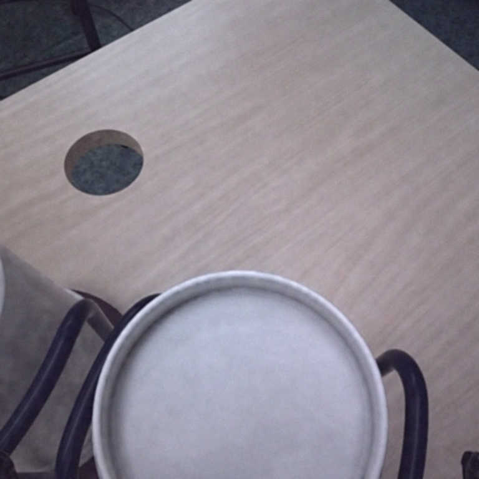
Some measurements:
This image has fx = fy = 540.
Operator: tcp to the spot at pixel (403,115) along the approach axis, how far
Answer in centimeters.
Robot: 29.6
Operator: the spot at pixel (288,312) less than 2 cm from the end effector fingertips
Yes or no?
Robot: No.
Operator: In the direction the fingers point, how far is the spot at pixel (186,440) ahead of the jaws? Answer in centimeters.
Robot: 1.5
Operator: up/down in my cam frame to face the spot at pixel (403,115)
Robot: up
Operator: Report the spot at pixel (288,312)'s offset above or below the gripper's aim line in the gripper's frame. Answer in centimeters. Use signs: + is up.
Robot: 1.4
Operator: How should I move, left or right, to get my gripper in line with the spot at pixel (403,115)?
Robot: right
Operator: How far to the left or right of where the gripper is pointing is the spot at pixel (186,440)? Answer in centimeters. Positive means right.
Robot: -1.0
